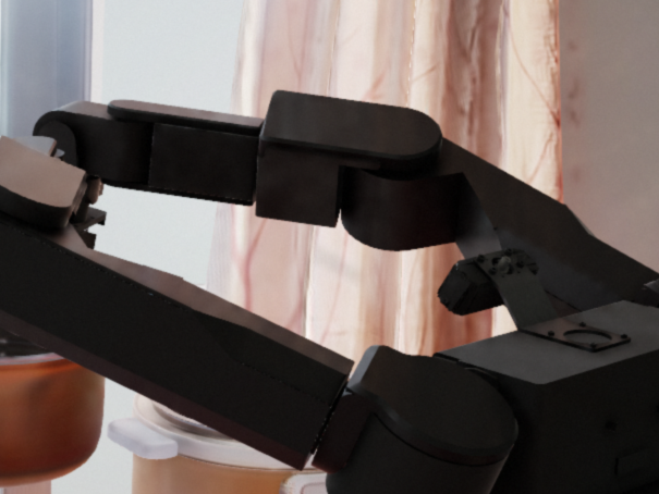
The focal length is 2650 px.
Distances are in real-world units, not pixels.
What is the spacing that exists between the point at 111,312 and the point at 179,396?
82mm

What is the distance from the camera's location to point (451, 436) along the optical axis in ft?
6.479

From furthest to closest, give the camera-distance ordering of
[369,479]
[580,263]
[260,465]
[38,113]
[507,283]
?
[38,113] → [260,465] → [580,263] → [507,283] → [369,479]

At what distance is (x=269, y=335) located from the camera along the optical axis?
2.026 meters

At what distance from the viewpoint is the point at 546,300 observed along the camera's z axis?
2.218 metres

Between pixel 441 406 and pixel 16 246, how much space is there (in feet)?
1.128

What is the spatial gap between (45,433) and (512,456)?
0.536 metres

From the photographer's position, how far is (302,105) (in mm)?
2491

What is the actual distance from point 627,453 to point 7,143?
1.846 feet

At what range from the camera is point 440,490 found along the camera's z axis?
198.4 cm

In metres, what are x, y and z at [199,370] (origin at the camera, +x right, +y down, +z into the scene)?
(-0.098, 0.094, 2.008)

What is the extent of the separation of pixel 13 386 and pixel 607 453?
22.67 inches

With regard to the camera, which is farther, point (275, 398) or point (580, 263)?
point (580, 263)

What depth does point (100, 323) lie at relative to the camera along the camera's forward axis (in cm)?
201.3

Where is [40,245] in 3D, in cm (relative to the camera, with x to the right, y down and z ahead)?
(-21.8, -0.1, 201.0)

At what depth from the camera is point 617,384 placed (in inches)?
83.42

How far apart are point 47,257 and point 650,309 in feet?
1.821

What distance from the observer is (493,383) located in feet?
6.781

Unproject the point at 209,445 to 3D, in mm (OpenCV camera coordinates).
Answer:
(-114, 190, 2531)

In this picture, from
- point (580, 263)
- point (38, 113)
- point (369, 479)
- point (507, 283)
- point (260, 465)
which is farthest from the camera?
point (38, 113)

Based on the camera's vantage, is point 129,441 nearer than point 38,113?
Yes

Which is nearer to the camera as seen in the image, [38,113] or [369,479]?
[369,479]

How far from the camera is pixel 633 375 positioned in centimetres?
213.4
